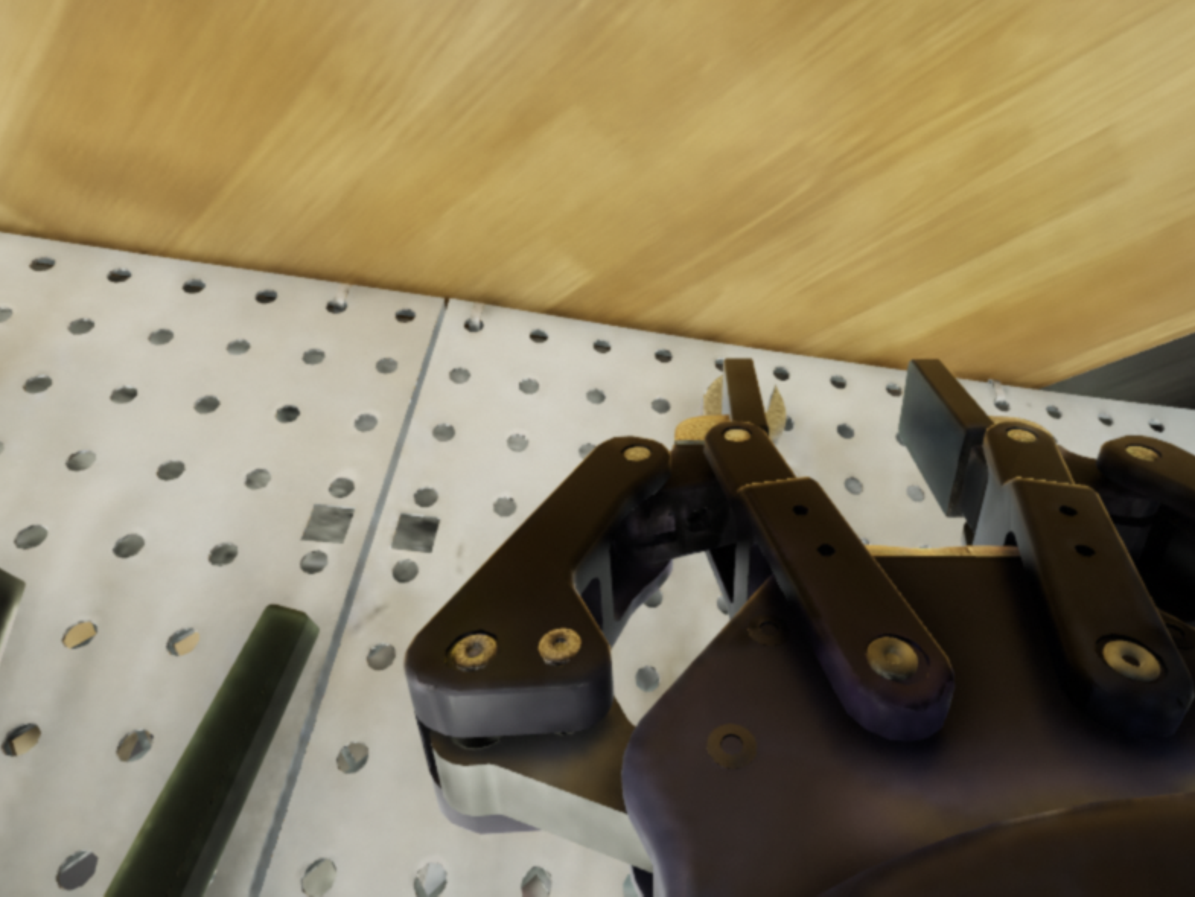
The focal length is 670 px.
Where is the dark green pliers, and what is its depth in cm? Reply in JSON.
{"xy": [177, 827], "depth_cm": 13.3}
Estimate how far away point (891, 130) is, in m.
0.21
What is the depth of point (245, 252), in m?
0.25
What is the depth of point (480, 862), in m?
0.16
